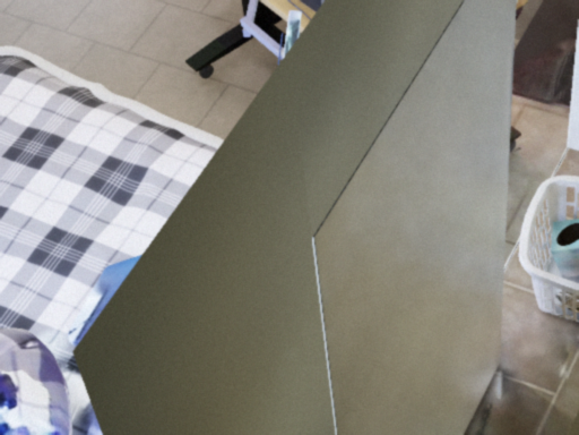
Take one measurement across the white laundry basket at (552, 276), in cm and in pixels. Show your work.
Physical span ≈ 39.3 cm
Edge pixels: (549, 178), (549, 313)
Span in pixels = 313 − 178 = 135 px
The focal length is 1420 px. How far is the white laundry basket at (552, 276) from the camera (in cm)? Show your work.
Depth = focal length × physical span / span in pixels = 1420 × 39.3 / 135 = 413.4 cm
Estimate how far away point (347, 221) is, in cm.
248.6
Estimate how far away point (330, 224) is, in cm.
241.3
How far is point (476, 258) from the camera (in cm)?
343.0
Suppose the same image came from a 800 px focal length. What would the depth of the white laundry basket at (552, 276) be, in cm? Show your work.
Depth = focal length × physical span / span in pixels = 800 × 39.3 / 135 = 232.9 cm
